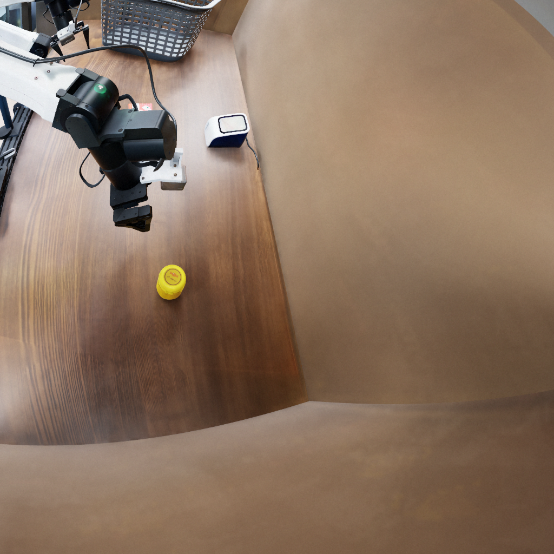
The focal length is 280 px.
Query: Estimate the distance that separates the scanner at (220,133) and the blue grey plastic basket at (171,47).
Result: 455 mm or so.
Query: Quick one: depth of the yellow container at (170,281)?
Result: It's about 512 mm away.
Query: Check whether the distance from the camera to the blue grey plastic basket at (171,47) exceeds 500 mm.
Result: yes
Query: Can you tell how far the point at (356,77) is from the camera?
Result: The point at (356,77) sits about 438 mm away.
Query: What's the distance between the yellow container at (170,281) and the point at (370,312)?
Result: roughly 381 mm
